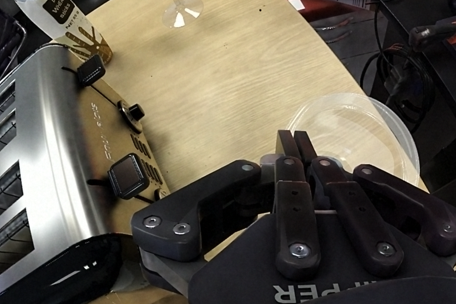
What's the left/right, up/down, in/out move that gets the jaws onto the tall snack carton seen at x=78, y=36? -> 29.6 centimeters to the left; 5.3 centimeters up; 29.4 centimeters forward
